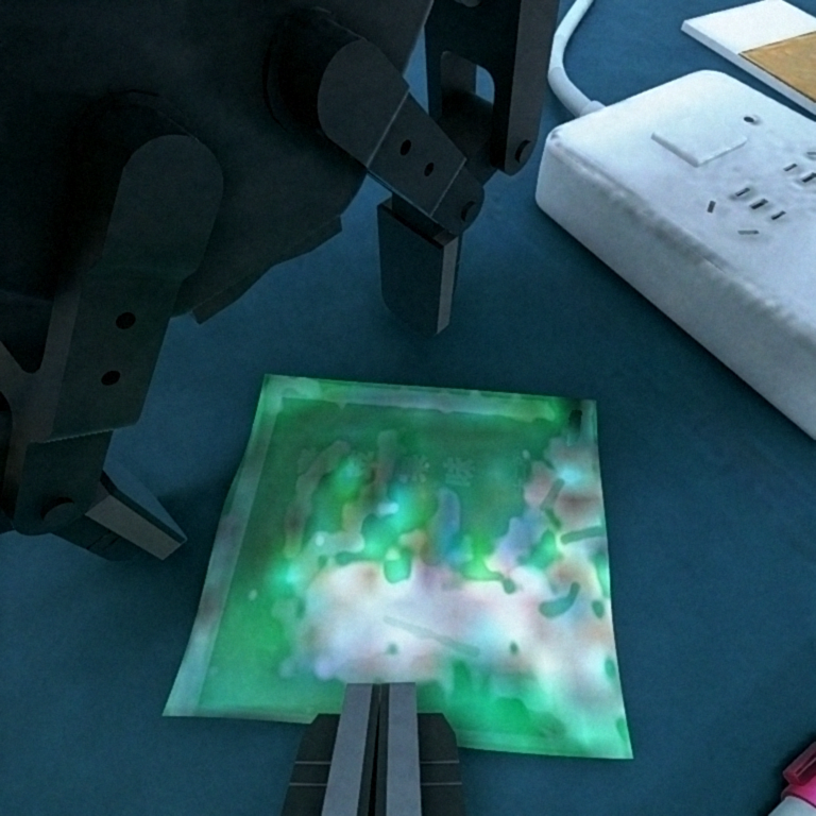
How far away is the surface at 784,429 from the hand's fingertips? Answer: 13.9cm
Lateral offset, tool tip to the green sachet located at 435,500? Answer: right: 1.2cm
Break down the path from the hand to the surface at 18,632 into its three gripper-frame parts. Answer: left: 8.6cm, then up: 0.8cm, then forward: 2.5cm
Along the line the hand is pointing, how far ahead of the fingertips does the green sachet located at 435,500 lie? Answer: 4.0cm
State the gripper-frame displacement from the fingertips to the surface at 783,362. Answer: right: 10.9cm, then up: 6.8cm, then forward: 5.8cm
